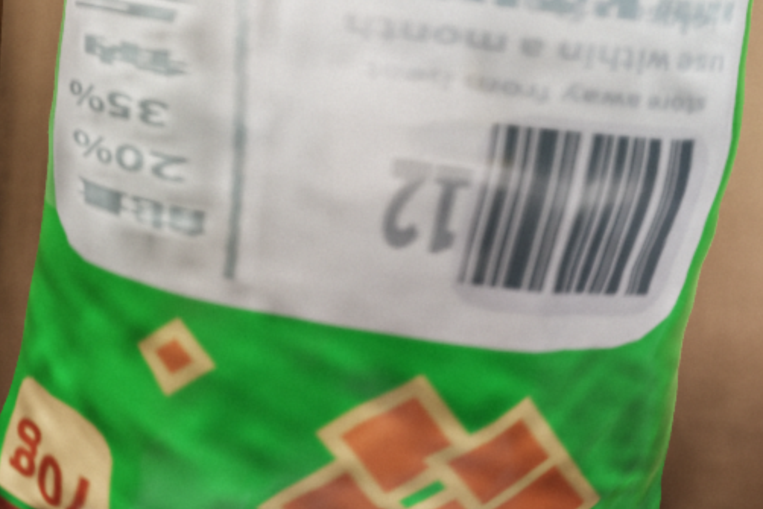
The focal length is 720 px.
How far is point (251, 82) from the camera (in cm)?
8.1
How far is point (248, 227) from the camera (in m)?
0.084
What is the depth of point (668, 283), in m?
0.089
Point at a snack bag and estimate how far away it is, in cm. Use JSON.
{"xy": [397, 163], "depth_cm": 7.9}
